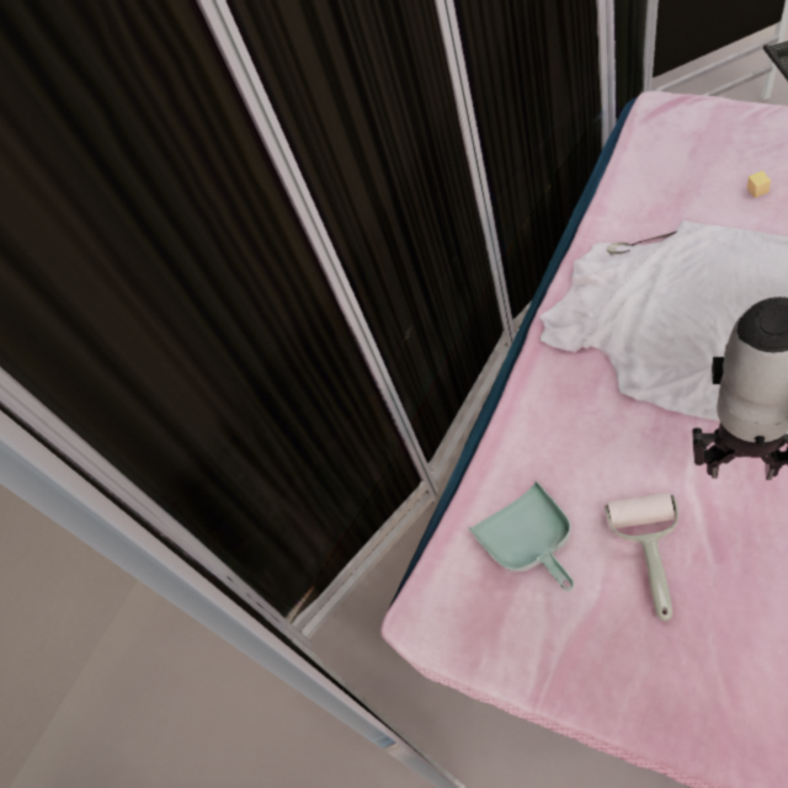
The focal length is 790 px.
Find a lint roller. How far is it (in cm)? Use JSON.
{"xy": [635, 509], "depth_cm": 126.1}
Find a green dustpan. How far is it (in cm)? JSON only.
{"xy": [522, 525], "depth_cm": 132.6}
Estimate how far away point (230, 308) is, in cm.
128.1
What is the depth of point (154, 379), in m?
1.23
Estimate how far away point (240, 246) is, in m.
1.23
